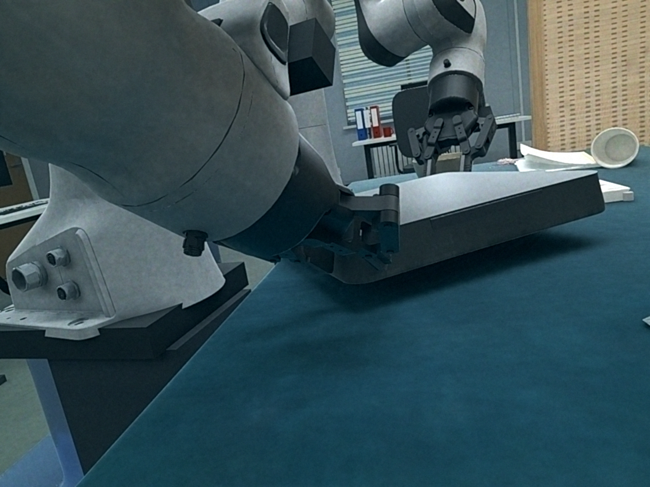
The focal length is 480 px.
Is the white book at (539, 159) nearer to the camera than pixel (483, 233), or the other way round?
=> pixel (483, 233)
Which is farther away in this picture, the white paper cup at (614, 142) or pixel (37, 389)?
=> white paper cup at (614, 142)
distance from camera to pixel (367, 3) in inches? Just the number.
=> 31.1
